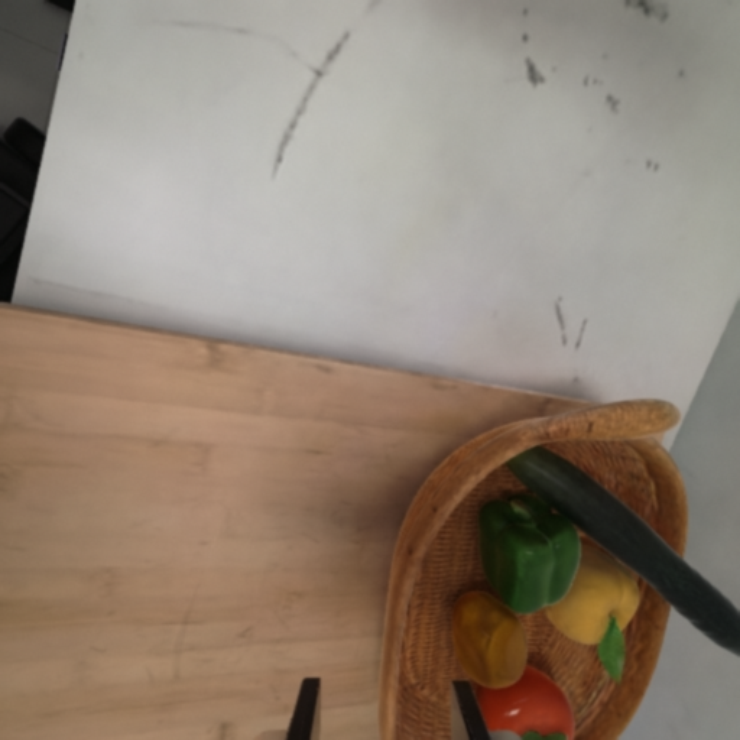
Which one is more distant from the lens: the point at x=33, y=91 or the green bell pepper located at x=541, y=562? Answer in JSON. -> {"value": "point at x=33, y=91"}
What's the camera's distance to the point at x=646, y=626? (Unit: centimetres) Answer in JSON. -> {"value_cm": 39.5}
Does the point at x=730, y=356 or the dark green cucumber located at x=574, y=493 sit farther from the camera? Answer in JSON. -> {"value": "point at x=730, y=356"}
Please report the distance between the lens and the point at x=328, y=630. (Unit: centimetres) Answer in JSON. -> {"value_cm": 36.9}
